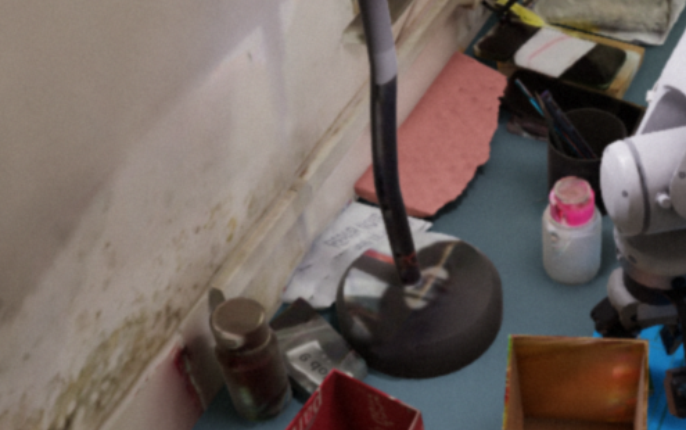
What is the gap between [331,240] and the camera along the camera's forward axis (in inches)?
47.29

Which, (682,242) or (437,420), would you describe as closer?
(682,242)

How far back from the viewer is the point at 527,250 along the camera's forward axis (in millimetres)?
1175

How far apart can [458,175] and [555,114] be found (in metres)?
0.132

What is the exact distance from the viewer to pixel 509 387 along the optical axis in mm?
897

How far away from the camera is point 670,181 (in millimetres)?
790

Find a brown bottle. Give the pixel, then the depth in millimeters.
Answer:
(255, 382), 1018 millimeters

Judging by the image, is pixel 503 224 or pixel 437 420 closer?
pixel 437 420

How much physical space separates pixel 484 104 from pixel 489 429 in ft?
1.427

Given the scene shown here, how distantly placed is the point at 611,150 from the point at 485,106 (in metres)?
0.495

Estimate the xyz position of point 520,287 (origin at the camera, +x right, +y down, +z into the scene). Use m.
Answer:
(0.185, 0.076, 1.140)

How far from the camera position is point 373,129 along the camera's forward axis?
3.176 feet

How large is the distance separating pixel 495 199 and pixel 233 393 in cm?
38.4

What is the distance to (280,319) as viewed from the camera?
1128 mm

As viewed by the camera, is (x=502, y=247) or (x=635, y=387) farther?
(x=502, y=247)

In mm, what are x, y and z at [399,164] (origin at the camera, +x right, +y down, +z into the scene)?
(65, -58, 1259)

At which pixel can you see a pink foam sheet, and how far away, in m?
[437, 174], 1.236 m

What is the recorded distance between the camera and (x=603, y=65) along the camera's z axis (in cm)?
131.8

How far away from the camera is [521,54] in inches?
53.31
